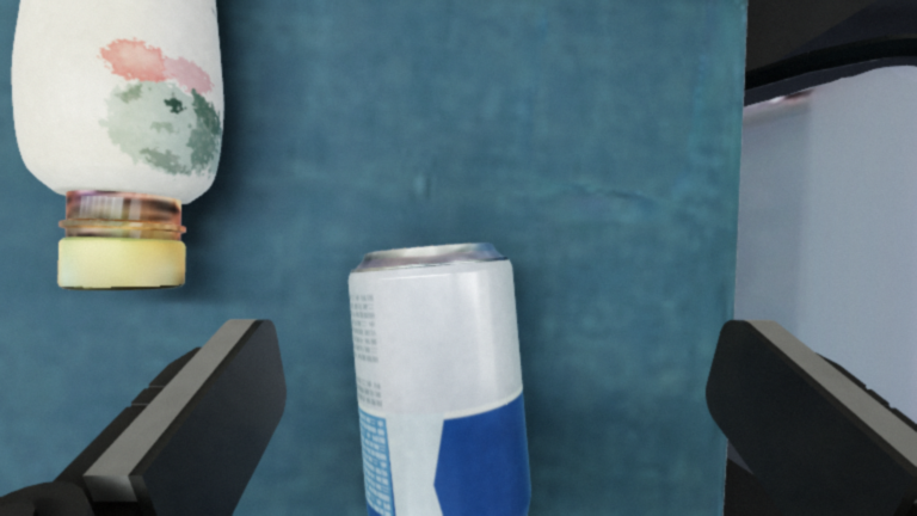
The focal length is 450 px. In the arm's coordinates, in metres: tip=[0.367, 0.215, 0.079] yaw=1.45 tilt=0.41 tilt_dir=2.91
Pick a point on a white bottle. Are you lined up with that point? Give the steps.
White bottle: pixel (106, 92)
Going straight down, the gripper lands at: (473, 313)
Error right in the image ≈ -0.119 m
Error up in the image ≈ 0.072 m
Image right, in the arm's axes = (cos(yaw), sin(yaw)) = (cos(1.45), sin(1.45)) = (0.121, 0.993)
Image up, in the arm's axes = (-sin(yaw), cos(yaw)) = (-0.993, 0.121)
Move = error right × image right + error up × image up = -0.119 × (0.121, 0.993) + 0.072 × (-0.993, 0.121) = (-0.086, -0.109) m
Goal = tip + move = (0.367, 0.215) + (-0.086, -0.109) = (0.281, 0.106) m
Length of the move = √((-0.086)² + (-0.109)²) = 0.139 m
Lined up (within 0.02 m)? 0.139 ≥ 0.02, so no
